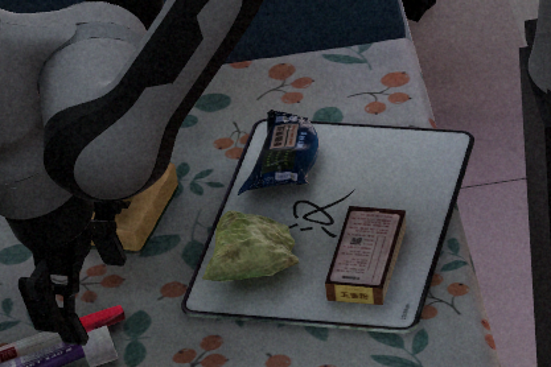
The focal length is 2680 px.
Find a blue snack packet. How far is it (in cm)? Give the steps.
Pixel: (291, 132)
Edge pixels: (260, 151), (310, 170)
Size in the image = sqrt((310 - 260)^2 + (170 - 151)^2) = 53 px
Physical size ≈ 5.6 cm
Depth = focal length * physical size / size in the image = 2680 * 5.6 / 53 = 283.2 cm
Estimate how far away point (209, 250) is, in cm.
260.5
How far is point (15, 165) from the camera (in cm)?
220.8
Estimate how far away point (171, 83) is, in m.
2.073
